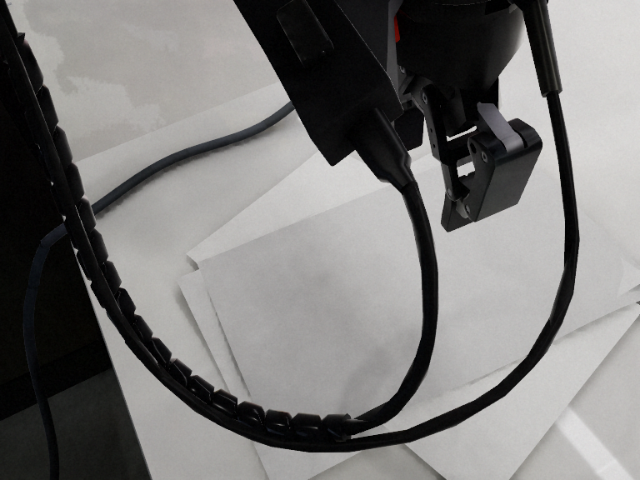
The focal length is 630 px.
Camera distance of the dark cord at (28,320)?
about 550 mm

Would you say pixel (485,371) lies more than 200 mm from where the camera is? Write 1 for yes and 0 for no.
1

Tell me the distance between the dark cord at (28,320) and pixel (469,395).
about 380 mm

Depth to pixel (578,119), please.
about 554 mm

Can you tell me whether pixel (105,419) or pixel (417,131) is closer to the camera?
pixel (417,131)

What is the distance between the camera and pixel (132,433)?
about 1354 mm

Compute the norm of the vector from pixel (105,419) to pixel (578,119).
about 1191 mm

More than 200 mm between the camera and pixel (469,395)? Write 1 for yes and 0 for no.
1

